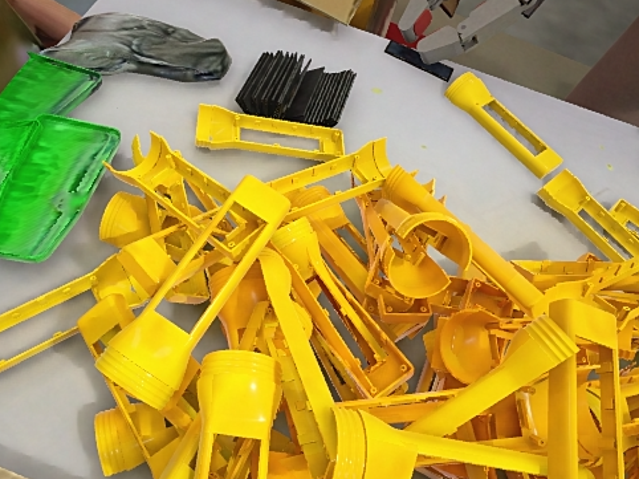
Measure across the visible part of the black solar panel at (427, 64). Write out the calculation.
Real size ≈ 9.5 cm
Edges: (387, 45), (450, 75)
Size in pixels = √((450 − 387)² + (75 − 45)²) = 70 px
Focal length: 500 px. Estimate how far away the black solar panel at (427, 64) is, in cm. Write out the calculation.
Depth = focal length × real size / size in pixels = 500 × 9.5 / 70 = 67.9 cm
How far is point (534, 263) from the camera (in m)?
0.455
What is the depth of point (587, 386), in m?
0.360
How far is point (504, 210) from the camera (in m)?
0.571
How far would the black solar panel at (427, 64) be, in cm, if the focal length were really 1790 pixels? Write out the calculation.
Depth = focal length × real size / size in pixels = 1790 × 9.5 / 70 = 242.9 cm
